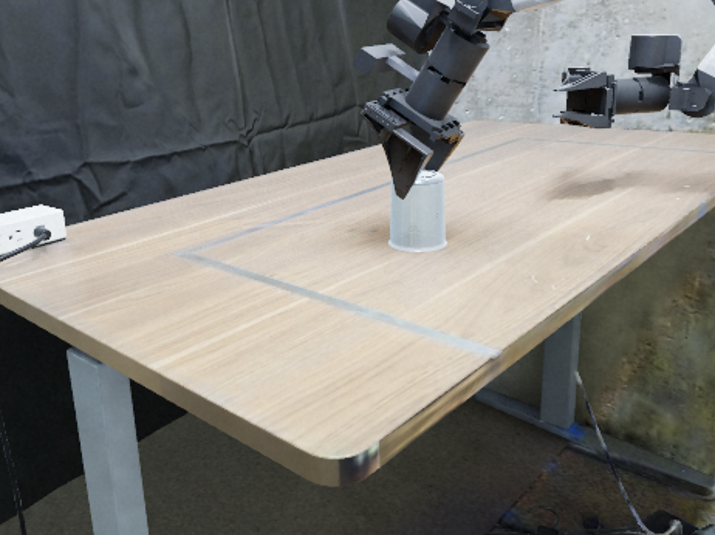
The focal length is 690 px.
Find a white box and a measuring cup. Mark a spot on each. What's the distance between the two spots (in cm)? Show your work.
White box: at (45, 223), depth ≈ 101.0 cm
Measuring cup: at (420, 211), depth ≈ 87.7 cm
Gap in the image plane ≈ 52.0 cm
Depth gap = 101.0 − 87.7 = 13.3 cm
Distance = √(gap in the image plane² + depth gap²) = √(52.0² + 13.3²) = 53.7 cm
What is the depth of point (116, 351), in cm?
66.6
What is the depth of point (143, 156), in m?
1.308
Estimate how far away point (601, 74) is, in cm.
102.0
